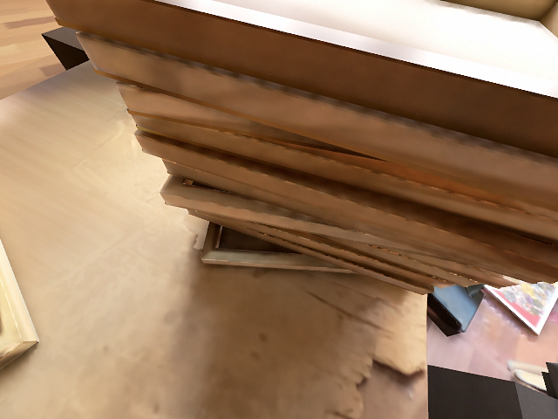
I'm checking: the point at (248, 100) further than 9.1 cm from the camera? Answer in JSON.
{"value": false}
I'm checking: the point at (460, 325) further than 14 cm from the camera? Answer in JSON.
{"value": true}
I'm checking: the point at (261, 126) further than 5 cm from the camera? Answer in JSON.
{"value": true}
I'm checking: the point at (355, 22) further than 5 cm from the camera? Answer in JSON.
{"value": true}
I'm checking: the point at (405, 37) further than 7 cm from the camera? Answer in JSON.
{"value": true}
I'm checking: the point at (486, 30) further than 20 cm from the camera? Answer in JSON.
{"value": false}
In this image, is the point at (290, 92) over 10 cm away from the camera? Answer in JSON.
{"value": false}
